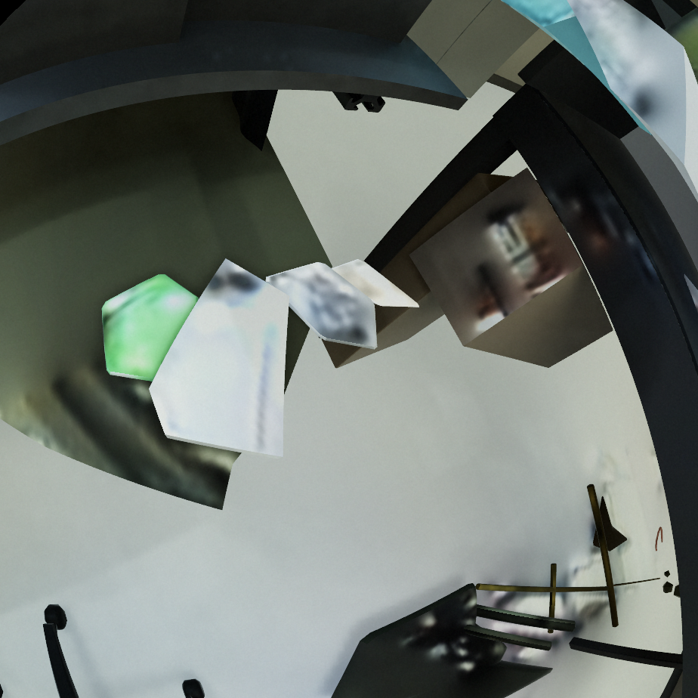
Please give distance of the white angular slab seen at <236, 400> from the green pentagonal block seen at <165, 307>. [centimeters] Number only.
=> 9
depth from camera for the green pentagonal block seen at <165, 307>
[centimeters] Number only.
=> 25
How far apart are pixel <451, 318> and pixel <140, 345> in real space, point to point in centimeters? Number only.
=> 44
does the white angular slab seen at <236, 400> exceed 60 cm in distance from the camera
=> no
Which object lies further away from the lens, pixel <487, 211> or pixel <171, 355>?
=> pixel <487, 211>
